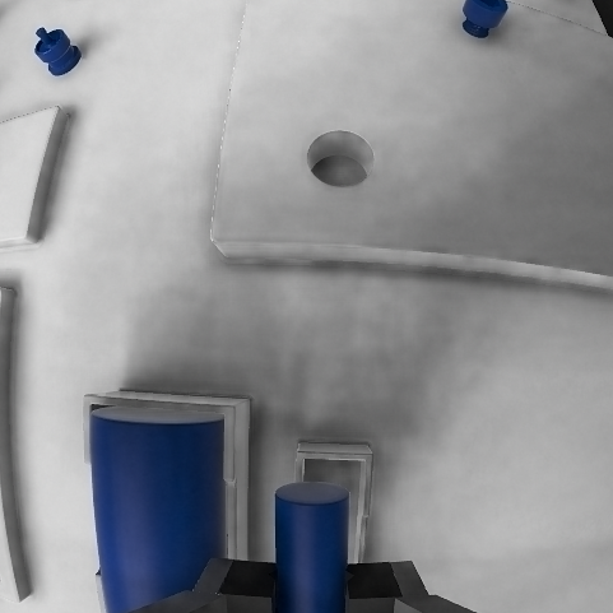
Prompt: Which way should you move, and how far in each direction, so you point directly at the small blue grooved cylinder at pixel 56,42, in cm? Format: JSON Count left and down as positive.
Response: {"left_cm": 9.3, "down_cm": -16.6}

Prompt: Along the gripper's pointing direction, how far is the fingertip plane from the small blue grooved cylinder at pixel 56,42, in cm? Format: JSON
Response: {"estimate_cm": 1.3}

